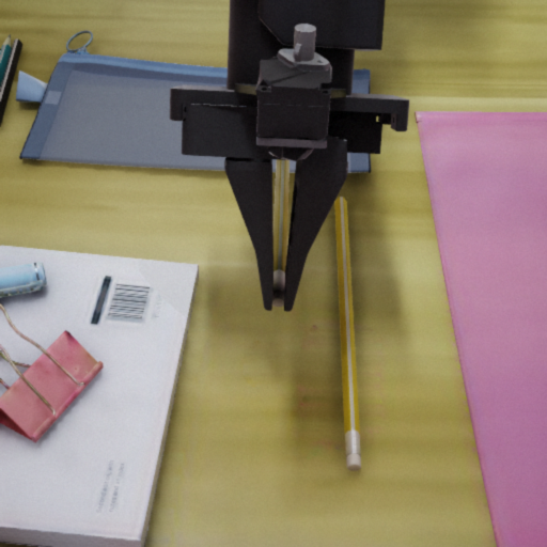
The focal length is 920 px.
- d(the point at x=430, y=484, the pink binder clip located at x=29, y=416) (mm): 189
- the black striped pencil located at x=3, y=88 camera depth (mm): 627
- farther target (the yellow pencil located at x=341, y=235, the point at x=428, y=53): point at x=428, y=53
